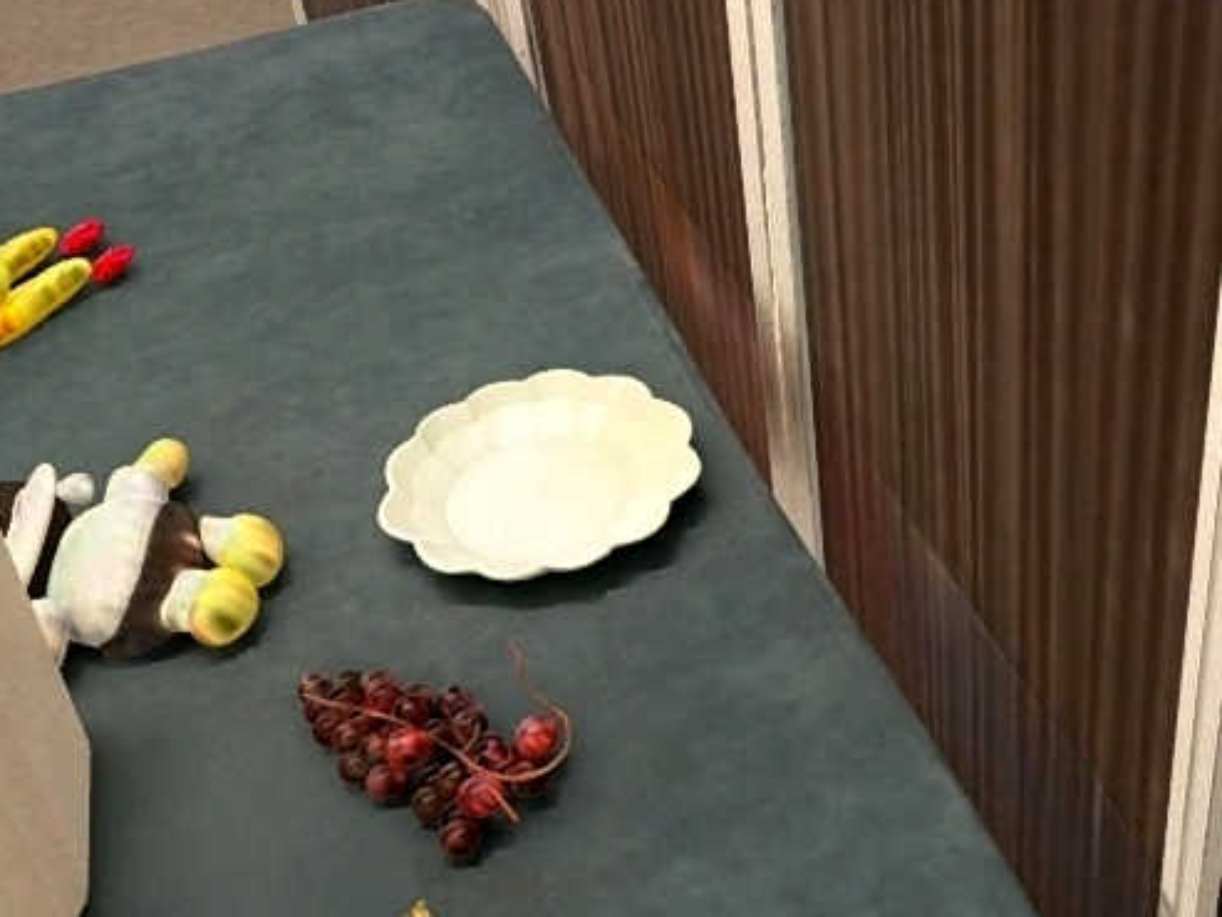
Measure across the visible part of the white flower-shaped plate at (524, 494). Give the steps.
Physical size ≈ 17.0 cm
Edge pixels: (379, 513), (688, 439)
Size in the image = √((688 − 379)² + (513 − 439)²) = 318 px
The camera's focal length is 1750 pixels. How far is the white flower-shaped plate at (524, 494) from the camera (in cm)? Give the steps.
Depth = focal length × physical size / size in the image = 1750 × 17.0 / 318 = 93.6 cm
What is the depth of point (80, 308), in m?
1.146
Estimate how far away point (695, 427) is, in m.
1.015
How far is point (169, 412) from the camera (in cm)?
105.2
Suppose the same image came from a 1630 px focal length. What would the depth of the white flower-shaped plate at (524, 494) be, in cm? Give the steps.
Depth = focal length × physical size / size in the image = 1630 × 17.0 / 318 = 87.1 cm
